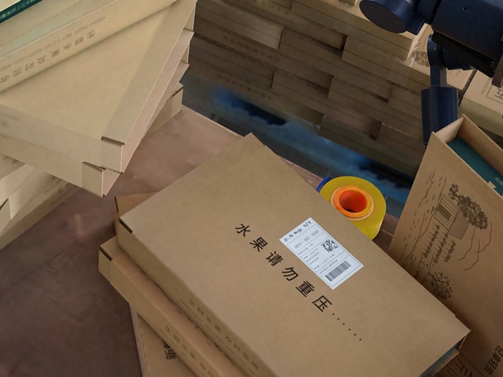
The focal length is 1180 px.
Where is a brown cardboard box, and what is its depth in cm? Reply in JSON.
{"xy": [430, 240], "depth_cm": 197.0}
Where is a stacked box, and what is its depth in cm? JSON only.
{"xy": [126, 80], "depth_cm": 180.4}
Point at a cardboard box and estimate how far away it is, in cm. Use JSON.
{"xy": [192, 336], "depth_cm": 195.5}
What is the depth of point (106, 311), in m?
2.132
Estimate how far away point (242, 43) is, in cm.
314.0
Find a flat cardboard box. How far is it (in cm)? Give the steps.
Position in the image: (340, 295)
Opposite edges: (223, 350), (352, 222)
Apparent size = √((352 - 223)² + (350 - 222)²) = 182 px
Real size ≈ 32.3 cm
Distance from the camera = focal length × real size / apparent size = 1180 × 32.3 / 182 = 209.4 cm
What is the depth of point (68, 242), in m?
2.208
